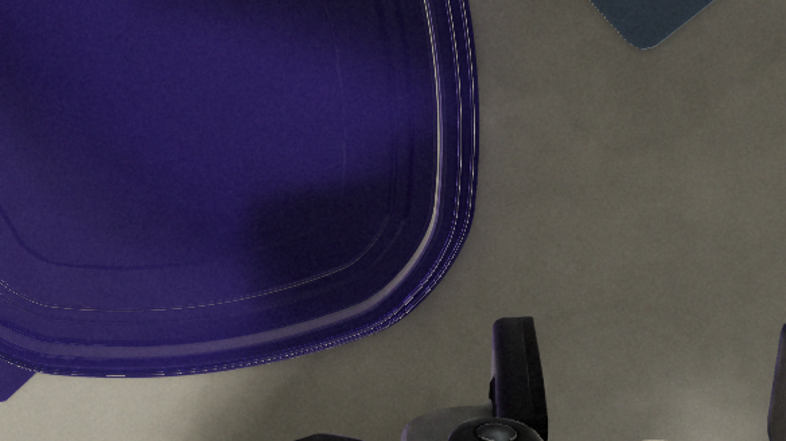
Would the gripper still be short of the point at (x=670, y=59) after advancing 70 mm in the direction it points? Yes
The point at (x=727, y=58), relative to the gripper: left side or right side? Right
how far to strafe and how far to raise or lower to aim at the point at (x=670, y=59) Right by 27 mm, up by 29 mm
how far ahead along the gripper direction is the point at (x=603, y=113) About 122 mm
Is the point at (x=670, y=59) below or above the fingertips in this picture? Above
